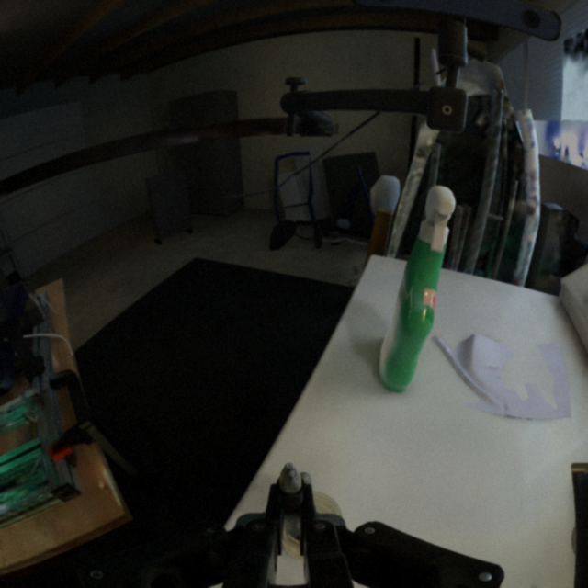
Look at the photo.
When the paper towel sheet at 479,354 and pixel 449,5 are compared by distance to the camera, the closer is pixel 449,5.
Given pixel 460,17 and the green spray bottle at 412,343, the farther one from the lens is the green spray bottle at 412,343.
Comparing pixel 340,504 with pixel 548,244, the object at greater depth is pixel 548,244.
The z-distance from the camera to pixel 304,378 is 1572 millimeters.
The distance from the camera to pixel 401,492 is 245 millimeters.
Between the paper towel sheet at 479,354 and the green spray bottle at 412,343, the distance is 175 millimeters.
